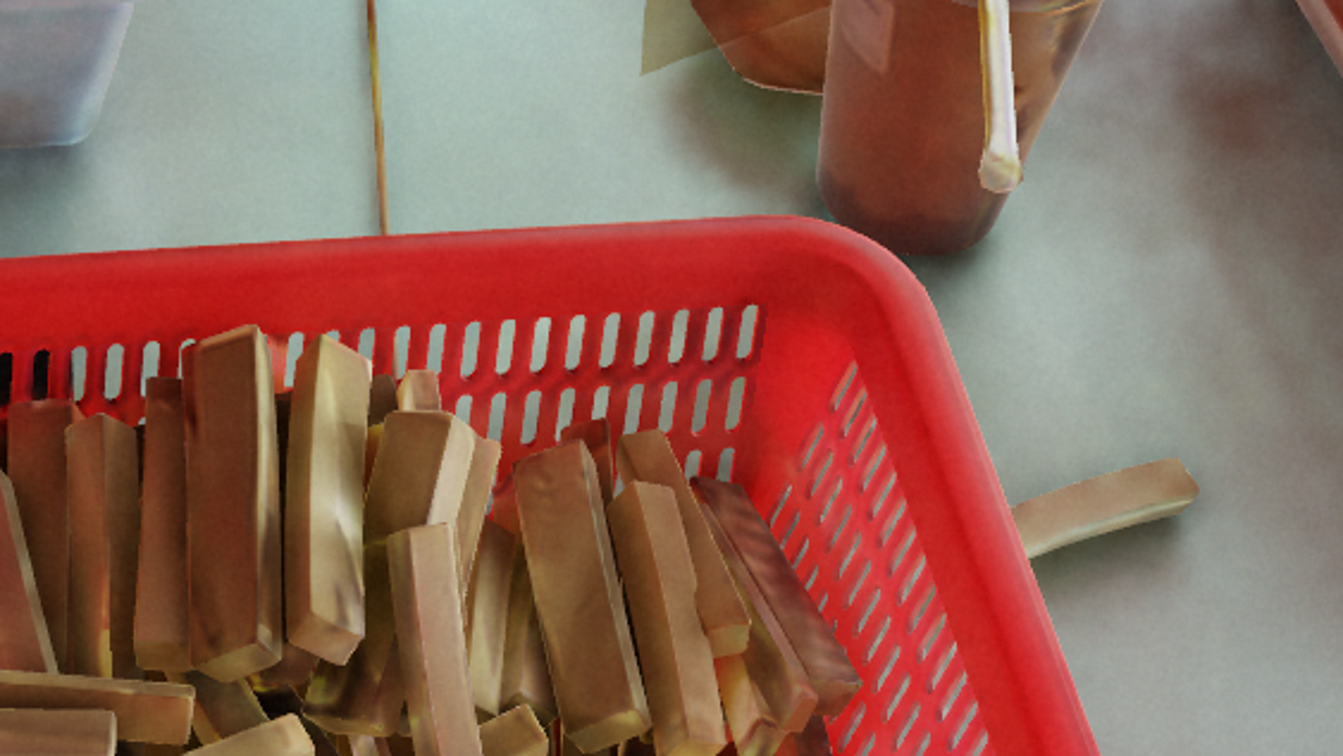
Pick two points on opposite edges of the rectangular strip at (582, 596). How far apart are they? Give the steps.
Real size ~ 2.3 cm
Edges: (536, 606), (619, 588)
Size in pixels = sqrt((619 - 536)**2 + (606 - 588)**2) = 85 px
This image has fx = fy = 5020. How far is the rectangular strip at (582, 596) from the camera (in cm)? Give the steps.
Distance = focal length * real size / size in pixels = 5020 * 2.3 / 85 = 135.8 cm
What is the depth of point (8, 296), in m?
1.334
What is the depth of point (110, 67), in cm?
150.3
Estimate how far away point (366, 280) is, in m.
1.363
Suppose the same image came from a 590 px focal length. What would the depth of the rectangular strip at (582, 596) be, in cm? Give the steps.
Distance = focal length * real size / size in pixels = 590 * 2.3 / 85 = 16.0 cm
